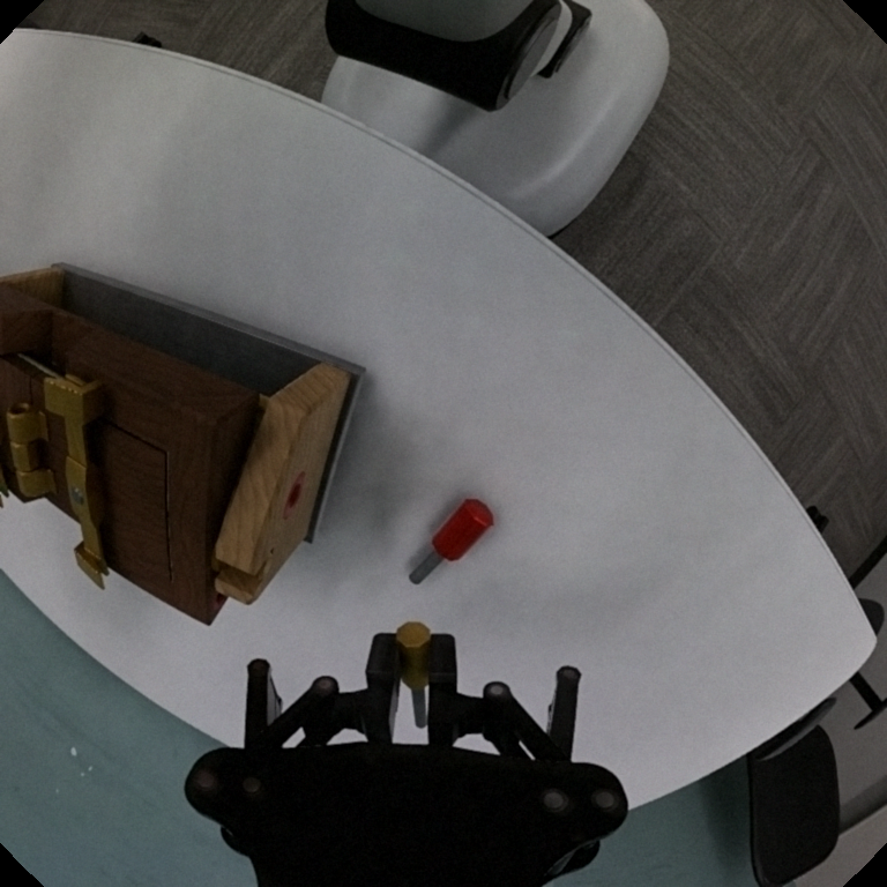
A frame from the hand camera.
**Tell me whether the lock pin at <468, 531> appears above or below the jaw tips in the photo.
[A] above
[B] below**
[A]

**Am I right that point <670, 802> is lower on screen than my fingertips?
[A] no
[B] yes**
[B]

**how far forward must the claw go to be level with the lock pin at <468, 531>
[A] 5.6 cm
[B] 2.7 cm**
[A]

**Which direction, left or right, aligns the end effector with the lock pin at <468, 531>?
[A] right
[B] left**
[A]

